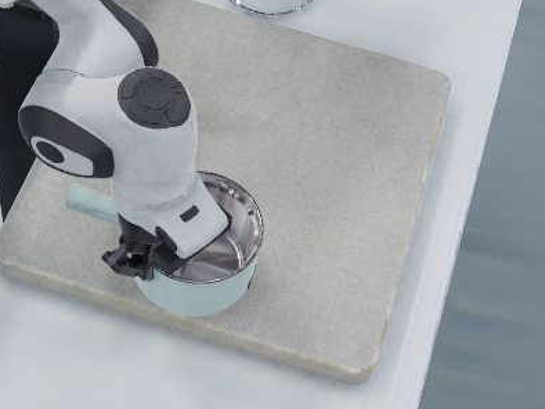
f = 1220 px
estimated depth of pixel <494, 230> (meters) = 2.67
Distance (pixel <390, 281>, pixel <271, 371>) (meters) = 0.20
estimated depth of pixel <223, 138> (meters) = 1.71
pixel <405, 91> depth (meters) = 1.79
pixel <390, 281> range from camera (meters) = 1.61
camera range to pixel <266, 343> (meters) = 1.55
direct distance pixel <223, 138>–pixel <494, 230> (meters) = 1.12
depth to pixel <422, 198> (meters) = 1.75
